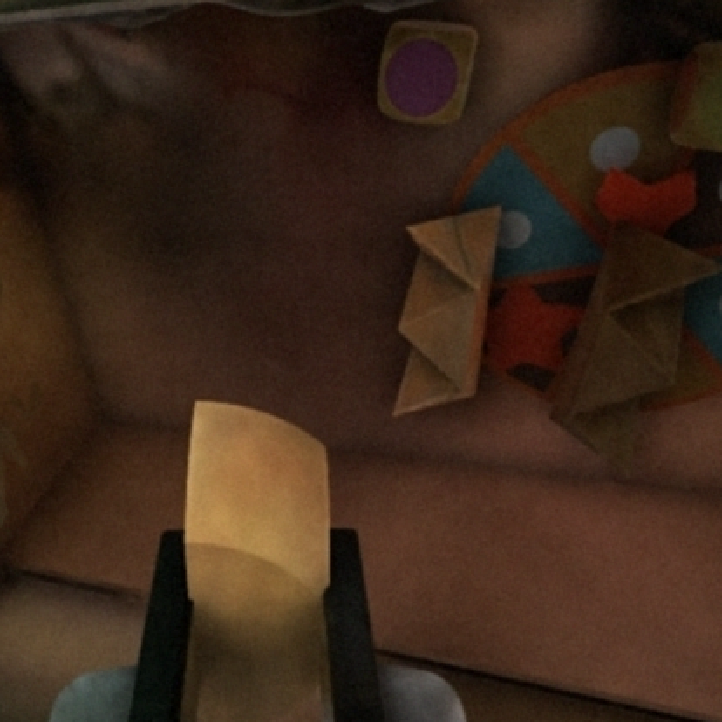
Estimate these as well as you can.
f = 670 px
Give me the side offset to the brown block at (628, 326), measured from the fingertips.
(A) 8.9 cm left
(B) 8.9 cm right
(B)
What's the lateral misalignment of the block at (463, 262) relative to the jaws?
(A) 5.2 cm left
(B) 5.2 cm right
(B)
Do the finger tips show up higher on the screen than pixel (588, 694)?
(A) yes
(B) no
(A)
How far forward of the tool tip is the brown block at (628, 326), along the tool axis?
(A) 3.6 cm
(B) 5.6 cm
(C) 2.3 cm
(B)
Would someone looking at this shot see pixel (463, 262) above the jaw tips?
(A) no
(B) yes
(B)
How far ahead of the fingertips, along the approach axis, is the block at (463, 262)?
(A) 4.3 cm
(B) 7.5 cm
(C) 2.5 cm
(B)
